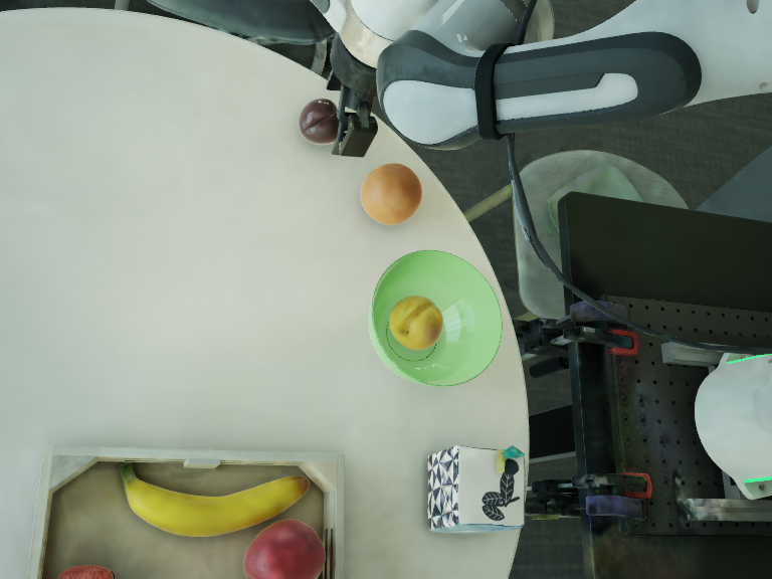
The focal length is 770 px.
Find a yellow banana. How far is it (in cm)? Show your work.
Pixel: (206, 512)
Edge pixels: (126, 497), (286, 509)
Apparent size = sqrt((286 - 126)^2 + (509 - 497)^2) = 160 px
Real size ≈ 15.3 cm
Depth = focal length * real size / apparent size = 770 * 15.3 / 160 = 73.6 cm
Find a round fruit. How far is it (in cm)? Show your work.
Pixel: (389, 192)
Edge pixels: (369, 215), (413, 171)
Apparent size = sqrt((413 - 369)^2 + (215 - 171)^2) = 62 px
Real size ≈ 7.3 cm
Depth = focal length * real size / apparent size = 770 * 7.3 / 62 = 90.7 cm
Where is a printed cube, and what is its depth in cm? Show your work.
Pixel: (458, 501)
Edge pixels: (428, 489), (524, 489)
Apparent size = 524 - 428 = 96 px
Real size ≈ 10.5 cm
Depth = focal length * real size / apparent size = 770 * 10.5 / 96 = 84.2 cm
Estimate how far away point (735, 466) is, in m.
0.934
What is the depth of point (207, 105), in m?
0.911
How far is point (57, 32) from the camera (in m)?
0.877
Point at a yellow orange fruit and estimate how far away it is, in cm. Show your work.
Pixel: (417, 327)
Edge pixels: (397, 303), (436, 342)
Apparent size = sqrt((436 - 397)^2 + (342 - 303)^2) = 55 px
Real size ≈ 6.2 cm
Depth = focal length * real size / apparent size = 770 * 6.2 / 55 = 86.8 cm
